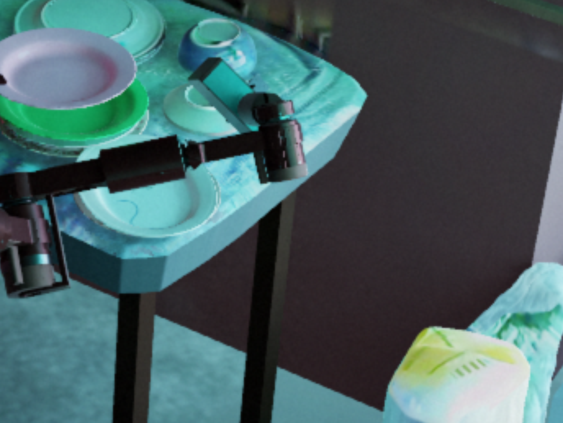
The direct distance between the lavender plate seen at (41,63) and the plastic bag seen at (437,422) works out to 0.8 m.
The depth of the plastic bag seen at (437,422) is 3.4 m.
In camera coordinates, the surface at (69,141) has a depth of 3.4 m.
